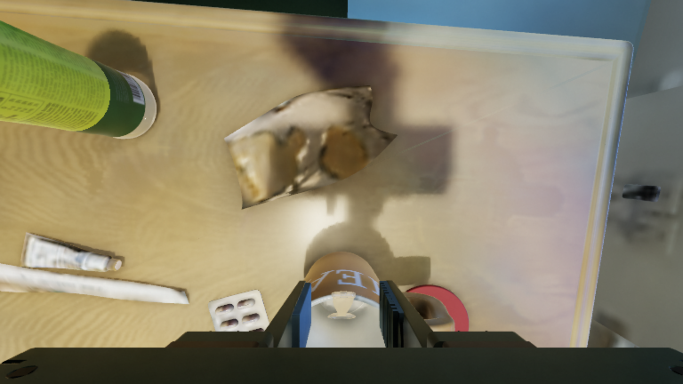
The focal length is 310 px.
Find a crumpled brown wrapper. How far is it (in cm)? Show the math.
Location: (332, 140)
Edge pixels: (233, 162), (371, 123)
Apparent size = sqrt((371 - 233)**2 + (162 - 123)**2) = 143 px
Physical size ~ 13.8 cm
Distance from the camera = focal length * physical size / apparent size = 310 * 13.8 / 143 = 29.9 cm
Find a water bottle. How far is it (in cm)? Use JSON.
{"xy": [106, 92], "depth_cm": 24.0}
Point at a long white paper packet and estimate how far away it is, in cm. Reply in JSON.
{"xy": [80, 284], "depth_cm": 32.2}
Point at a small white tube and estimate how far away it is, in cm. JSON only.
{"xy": [33, 256], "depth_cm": 31.6}
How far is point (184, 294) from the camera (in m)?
0.323
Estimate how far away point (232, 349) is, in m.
0.071
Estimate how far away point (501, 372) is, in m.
0.061
